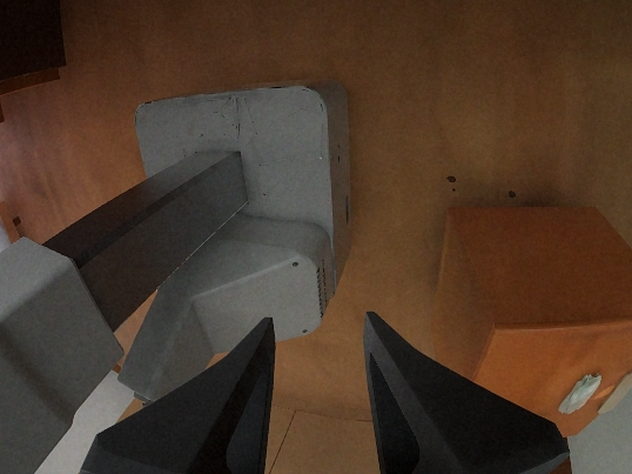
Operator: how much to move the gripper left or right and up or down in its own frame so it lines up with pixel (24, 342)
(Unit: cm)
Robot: You'd move 28.5 cm left and 11.4 cm down.
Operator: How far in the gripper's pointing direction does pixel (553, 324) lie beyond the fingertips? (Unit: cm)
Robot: 16.1 cm or so.
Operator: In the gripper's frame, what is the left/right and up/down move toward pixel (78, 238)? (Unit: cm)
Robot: You'd move 31.6 cm left and 8.1 cm down.
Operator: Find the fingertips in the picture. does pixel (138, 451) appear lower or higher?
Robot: In the picture, pixel (138, 451) appears lower than the fingertips.
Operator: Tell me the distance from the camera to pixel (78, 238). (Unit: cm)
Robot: Close to 32.0 cm.
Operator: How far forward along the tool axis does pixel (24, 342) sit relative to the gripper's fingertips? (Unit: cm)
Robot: Approximately 4.5 cm.
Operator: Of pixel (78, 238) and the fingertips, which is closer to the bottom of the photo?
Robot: The fingertips are nearer the bottom of the photo than pixel (78, 238).
